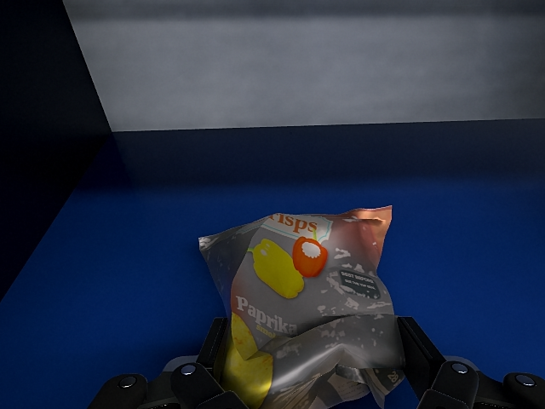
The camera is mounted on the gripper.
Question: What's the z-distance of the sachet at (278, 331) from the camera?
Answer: roughly 15.3 cm

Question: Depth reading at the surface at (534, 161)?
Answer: roughly 33.7 cm

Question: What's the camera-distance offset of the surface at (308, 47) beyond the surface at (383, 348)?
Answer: roughly 20.3 cm

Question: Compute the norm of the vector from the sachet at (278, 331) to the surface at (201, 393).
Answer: roughly 5.4 cm

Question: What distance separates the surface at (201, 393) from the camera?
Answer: roughly 10.5 cm

